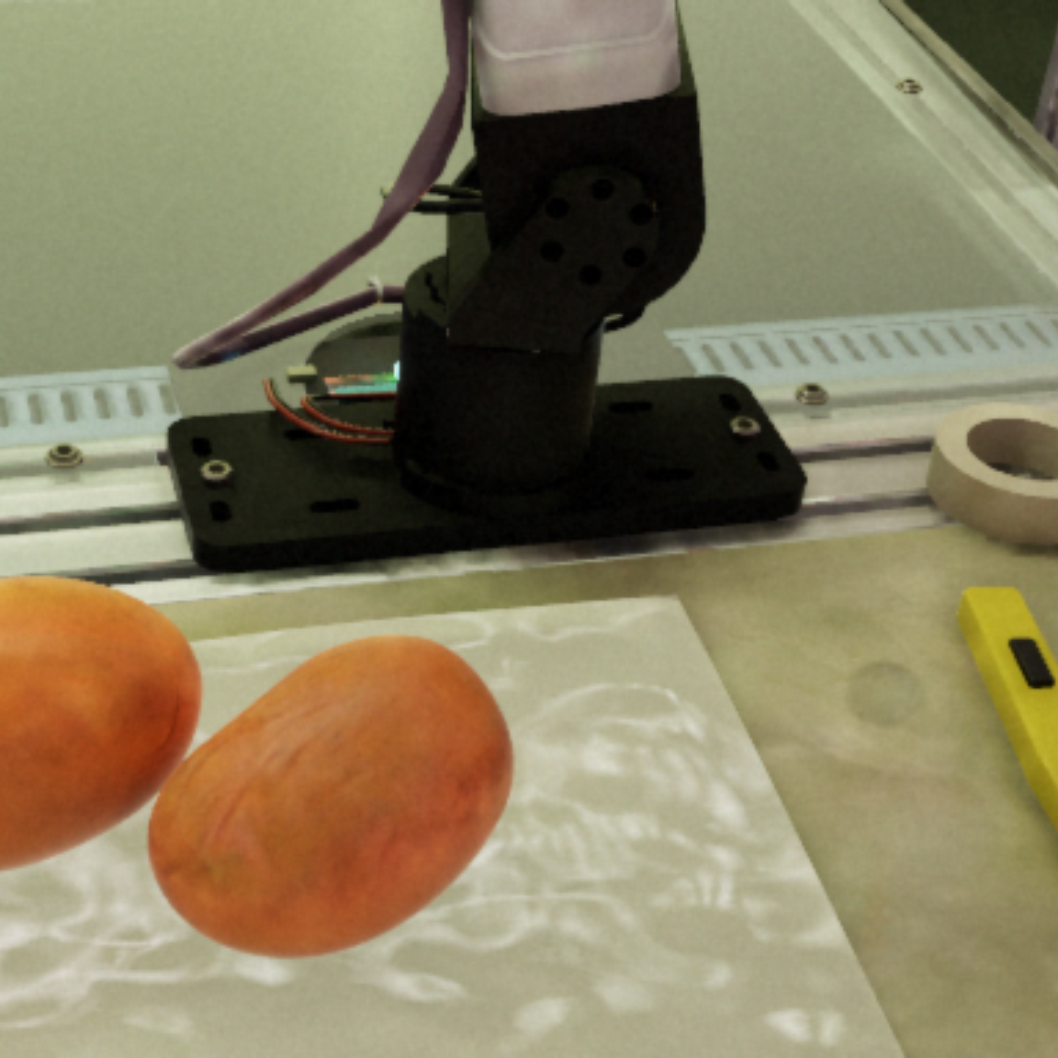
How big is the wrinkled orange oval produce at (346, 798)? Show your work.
Physical size ≈ 9.0 cm
Edges: (190, 926), (484, 686)
Size in pixels = sqrt((484 - 190)^2 + (926 - 686)^2) = 380 px
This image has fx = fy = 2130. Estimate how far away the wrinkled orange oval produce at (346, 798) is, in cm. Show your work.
Depth = focal length * physical size / size in pixels = 2130 * 9.0 / 380 = 50.4 cm
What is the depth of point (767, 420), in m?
0.716
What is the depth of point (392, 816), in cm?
49.0
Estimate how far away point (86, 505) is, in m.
0.666
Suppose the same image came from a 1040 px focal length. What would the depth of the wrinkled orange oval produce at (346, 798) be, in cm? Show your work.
Depth = focal length * physical size / size in pixels = 1040 * 9.0 / 380 = 24.6 cm
